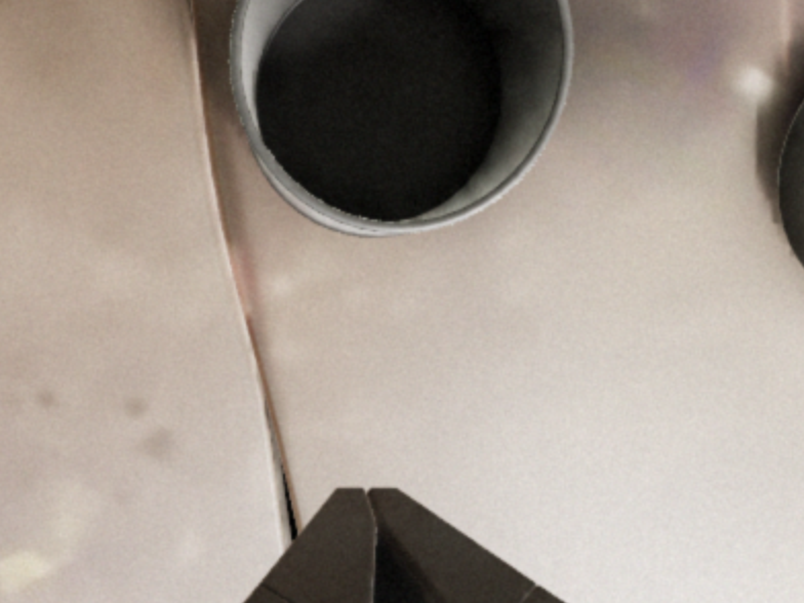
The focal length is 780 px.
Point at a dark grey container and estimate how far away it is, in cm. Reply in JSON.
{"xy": [417, 39], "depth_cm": 16.8}
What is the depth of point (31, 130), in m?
0.18
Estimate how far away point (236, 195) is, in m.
0.18
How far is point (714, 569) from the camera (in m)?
0.20
